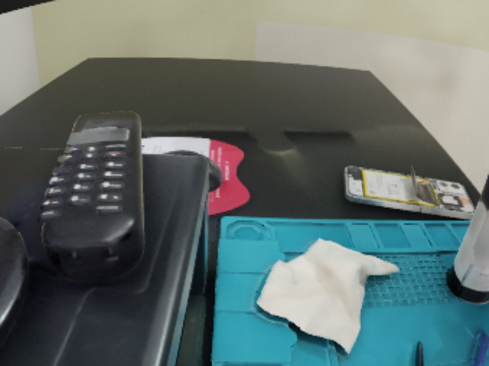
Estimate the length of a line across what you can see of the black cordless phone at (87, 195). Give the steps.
Physical size ≈ 5.0 cm
Opposite edges: (45, 197), (142, 194)
Apparent size = √((142 - 45)² + (197 - 194)²) = 97 px
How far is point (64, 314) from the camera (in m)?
0.156
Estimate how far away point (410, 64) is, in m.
0.944
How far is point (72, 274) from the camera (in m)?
0.167
